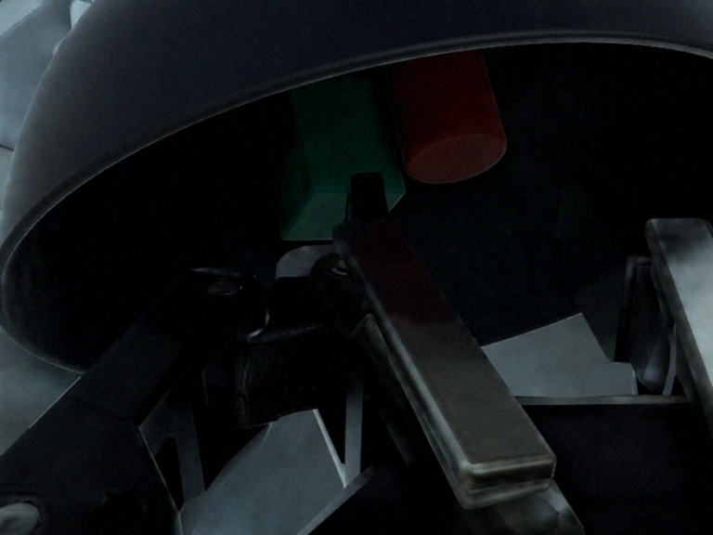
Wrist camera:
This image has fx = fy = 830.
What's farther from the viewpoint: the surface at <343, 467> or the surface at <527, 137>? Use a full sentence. Seen from the camera, of the surface at <343, 467> and the surface at <527, 137> the further one is the surface at <527, 137>.
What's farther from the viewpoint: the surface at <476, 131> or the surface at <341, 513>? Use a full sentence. Seen from the camera, of the surface at <476, 131> and the surface at <341, 513> the further one is the surface at <476, 131>.
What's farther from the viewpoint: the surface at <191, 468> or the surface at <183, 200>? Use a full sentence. Seen from the camera, of the surface at <191, 468> and the surface at <183, 200> the further one is the surface at <183, 200>.
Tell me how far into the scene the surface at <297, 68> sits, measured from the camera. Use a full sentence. The distance from the camera to the surface at <297, 68> is 10.8cm.
